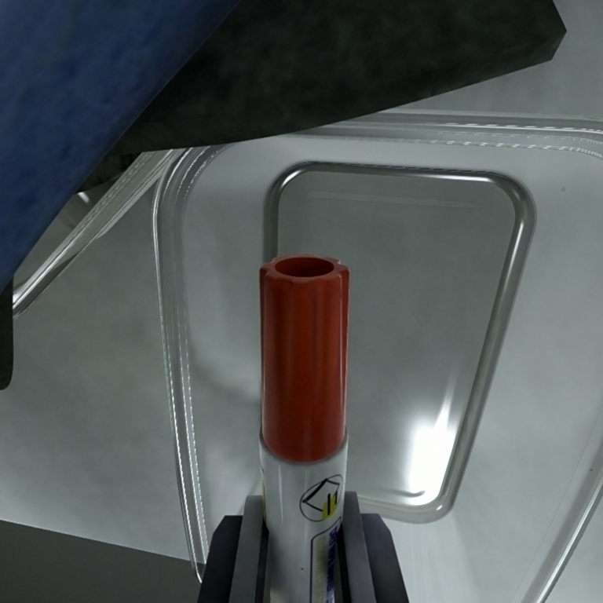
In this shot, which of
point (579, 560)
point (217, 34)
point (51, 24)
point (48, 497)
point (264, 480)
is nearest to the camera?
point (51, 24)

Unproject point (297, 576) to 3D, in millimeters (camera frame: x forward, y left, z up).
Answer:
(86, 1, -63)

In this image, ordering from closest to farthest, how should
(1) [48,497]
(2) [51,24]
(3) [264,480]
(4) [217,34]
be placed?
(2) [51,24]
(4) [217,34]
(3) [264,480]
(1) [48,497]

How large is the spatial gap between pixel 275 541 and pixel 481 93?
129 millimetres

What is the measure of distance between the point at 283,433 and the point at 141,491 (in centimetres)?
18.5

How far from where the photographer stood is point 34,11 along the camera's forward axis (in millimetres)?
31

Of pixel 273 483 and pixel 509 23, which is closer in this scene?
pixel 509 23

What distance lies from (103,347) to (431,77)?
0.17m

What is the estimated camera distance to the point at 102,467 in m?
0.21

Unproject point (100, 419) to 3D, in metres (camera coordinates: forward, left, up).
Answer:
(0.195, 0.104, -0.061)

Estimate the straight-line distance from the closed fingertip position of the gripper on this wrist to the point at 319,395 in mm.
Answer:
53

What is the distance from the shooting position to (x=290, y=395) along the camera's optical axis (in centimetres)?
6.6

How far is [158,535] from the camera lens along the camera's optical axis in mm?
225

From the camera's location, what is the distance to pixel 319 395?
2.63 inches

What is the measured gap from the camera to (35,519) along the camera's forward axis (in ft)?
0.81

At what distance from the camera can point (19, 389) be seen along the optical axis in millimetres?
199

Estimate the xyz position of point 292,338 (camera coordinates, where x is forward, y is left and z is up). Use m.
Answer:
(0.062, 0.001, -0.006)

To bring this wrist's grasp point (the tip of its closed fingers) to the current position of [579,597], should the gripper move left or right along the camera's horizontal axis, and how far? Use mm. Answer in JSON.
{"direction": "right", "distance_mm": 129}

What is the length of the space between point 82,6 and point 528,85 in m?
0.12

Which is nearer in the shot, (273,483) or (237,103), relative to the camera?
(237,103)

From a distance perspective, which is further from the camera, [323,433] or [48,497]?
[48,497]

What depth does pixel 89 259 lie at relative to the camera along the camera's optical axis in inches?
6.19

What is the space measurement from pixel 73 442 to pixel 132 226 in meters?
0.14

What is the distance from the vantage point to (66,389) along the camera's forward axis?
191 mm

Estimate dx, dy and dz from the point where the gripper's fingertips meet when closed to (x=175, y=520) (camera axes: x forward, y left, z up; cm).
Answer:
(11.5, 7.3, -6.8)

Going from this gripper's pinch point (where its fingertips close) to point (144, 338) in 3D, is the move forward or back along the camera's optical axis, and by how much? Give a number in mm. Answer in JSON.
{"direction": "forward", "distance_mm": 67}
